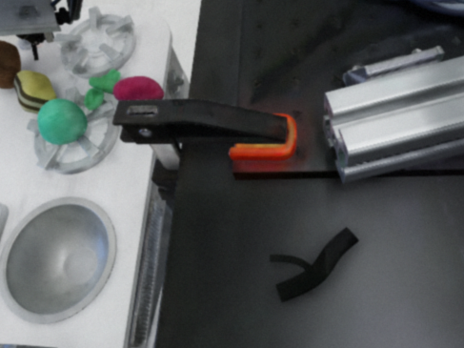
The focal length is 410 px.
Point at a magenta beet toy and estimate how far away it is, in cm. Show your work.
Pixel: (110, 83)
Edges: (86, 92), (155, 81)
Span in the image = √((155 − 86)² + (92 − 81)²) = 70 px
Real span ≈ 10.5 cm
Distance from the camera = focal length × real span ÷ span in the image = 410 × 10.5 ÷ 70 = 61.5 cm
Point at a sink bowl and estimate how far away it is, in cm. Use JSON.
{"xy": [35, 269], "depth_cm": 57.3}
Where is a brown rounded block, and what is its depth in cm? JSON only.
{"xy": [8, 59], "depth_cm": 63.7}
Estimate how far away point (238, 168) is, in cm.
24.4
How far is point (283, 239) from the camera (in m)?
0.232
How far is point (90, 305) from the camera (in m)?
0.497
